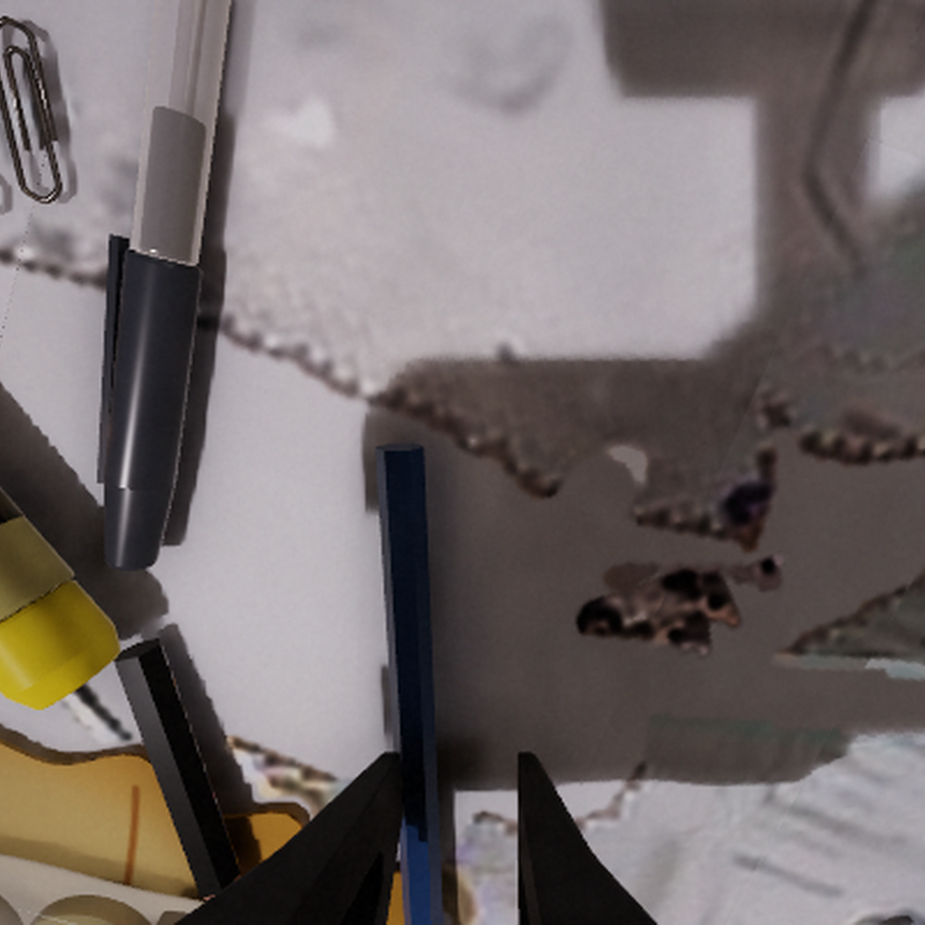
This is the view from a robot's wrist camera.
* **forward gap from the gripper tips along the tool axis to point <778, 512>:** 0.8 centimetres
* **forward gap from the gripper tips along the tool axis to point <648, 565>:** 0.7 centimetres
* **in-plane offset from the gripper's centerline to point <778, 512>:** right by 5.7 centimetres / up by 4.9 centimetres
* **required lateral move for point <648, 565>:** right
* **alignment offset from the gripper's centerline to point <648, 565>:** right by 3.4 centimetres / up by 3.9 centimetres
